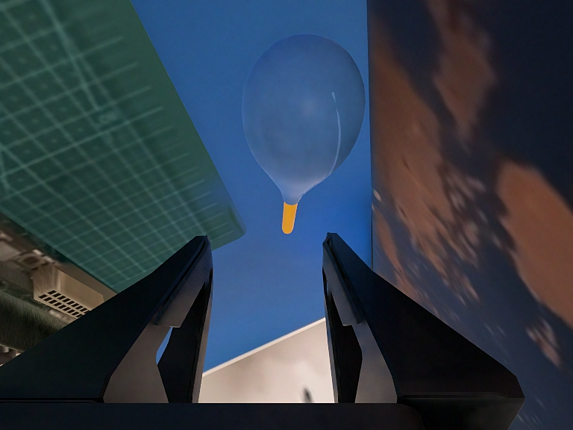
* **the blue teardrop-shaped bulb @ (306, 139)/the spot at pixel (382, 215) closer to camera:** the blue teardrop-shaped bulb @ (306, 139)
* **the spot at pixel (151, 44) z-depth:** 135mm
* **range delta the spot at pixel (84, 295) minus the spot at pixel (427, 98):** 62mm
* **more remote of the spot at pixel (552, 381) and the spot at pixel (418, 366):** the spot at pixel (552, 381)
* **straight-line distance the spot at pixel (418, 366) to the blue teardrop-shaped bulb @ (306, 139):** 85mm
* **Euclidean the spot at pixel (84, 295)–the spot at pixel (94, 334):** 138mm
